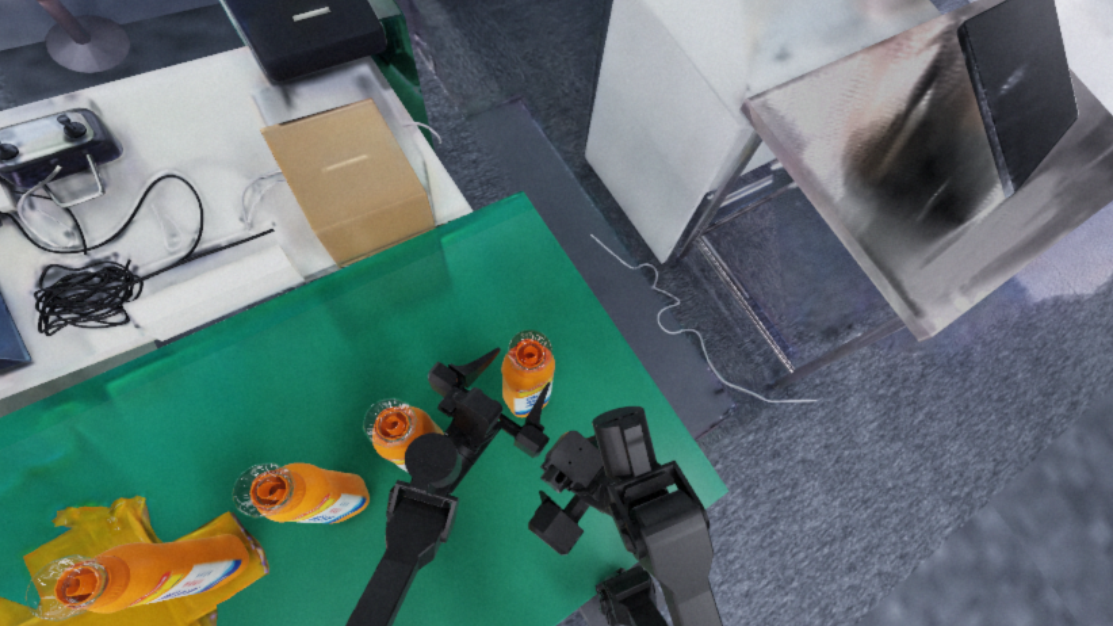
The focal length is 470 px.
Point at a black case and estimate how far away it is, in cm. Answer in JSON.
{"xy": [345, 26], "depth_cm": 105.3}
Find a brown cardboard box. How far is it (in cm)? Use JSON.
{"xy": [362, 198], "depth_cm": 87.3}
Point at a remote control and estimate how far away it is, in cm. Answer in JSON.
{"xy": [81, 133], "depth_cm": 88.8}
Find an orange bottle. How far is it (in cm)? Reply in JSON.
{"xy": [221, 554], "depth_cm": 70.1}
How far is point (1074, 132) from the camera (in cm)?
146.9
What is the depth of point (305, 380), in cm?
87.6
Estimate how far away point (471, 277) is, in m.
0.992
